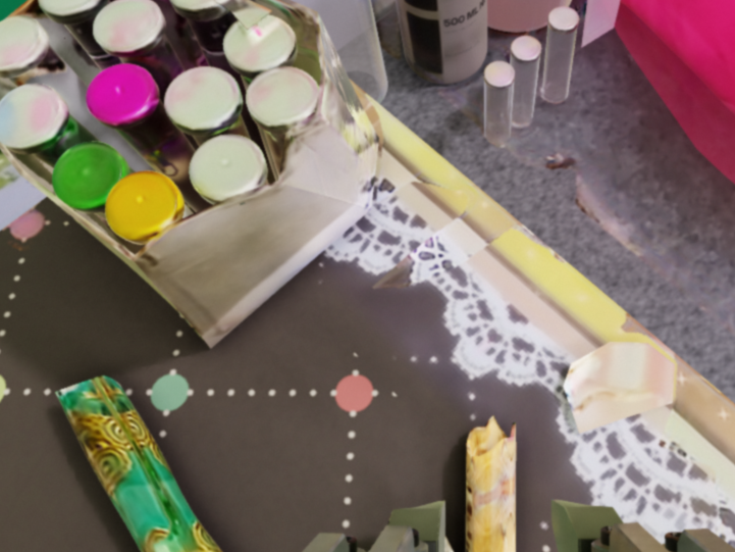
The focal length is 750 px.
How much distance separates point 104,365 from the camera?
0.297 m

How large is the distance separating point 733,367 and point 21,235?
0.446m

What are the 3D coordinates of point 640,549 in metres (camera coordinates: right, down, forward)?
(0.049, 0.049, 0.129)

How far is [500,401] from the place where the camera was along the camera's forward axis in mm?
271

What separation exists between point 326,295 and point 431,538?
14.2 centimetres

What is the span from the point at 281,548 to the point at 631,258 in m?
0.381

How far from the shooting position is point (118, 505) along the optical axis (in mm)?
256

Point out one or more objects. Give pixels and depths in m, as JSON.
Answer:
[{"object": "long gold roll", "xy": [482, 524], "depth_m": 0.239}, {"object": "white-capped container", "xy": [21, 131], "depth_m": 0.233}, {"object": "green roll", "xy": [155, 501], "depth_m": 0.253}]

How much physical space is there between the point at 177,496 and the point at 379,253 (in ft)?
0.374

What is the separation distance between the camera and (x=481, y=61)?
2.048 feet

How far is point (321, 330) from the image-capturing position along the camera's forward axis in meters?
0.291

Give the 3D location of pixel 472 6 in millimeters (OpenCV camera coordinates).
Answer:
(79, -203, 551)

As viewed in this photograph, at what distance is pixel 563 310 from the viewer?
0.281 metres

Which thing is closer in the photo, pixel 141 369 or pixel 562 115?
pixel 141 369

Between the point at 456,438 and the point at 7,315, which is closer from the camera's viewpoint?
the point at 456,438

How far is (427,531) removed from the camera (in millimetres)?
173

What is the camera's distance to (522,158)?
594 millimetres

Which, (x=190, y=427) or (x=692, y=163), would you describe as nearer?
(x=190, y=427)
